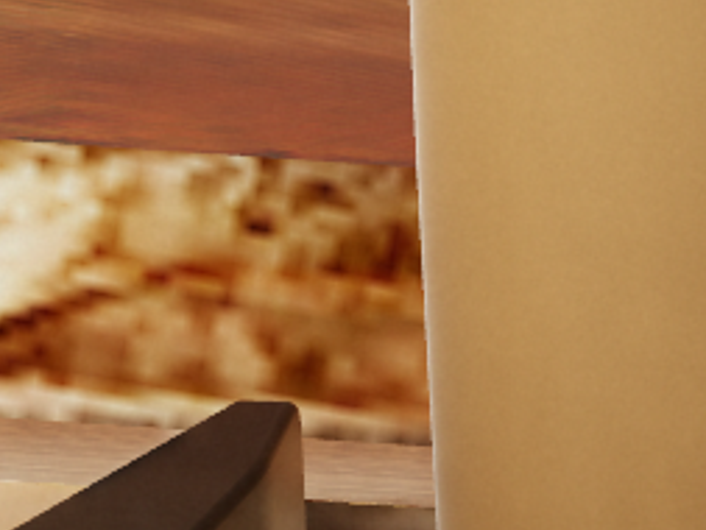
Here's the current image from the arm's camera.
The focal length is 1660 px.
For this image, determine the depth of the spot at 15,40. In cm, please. 18.0
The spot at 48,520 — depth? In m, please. 0.085
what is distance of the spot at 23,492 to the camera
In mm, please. 112
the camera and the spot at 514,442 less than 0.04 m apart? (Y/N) N.
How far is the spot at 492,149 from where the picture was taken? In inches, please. 3.4
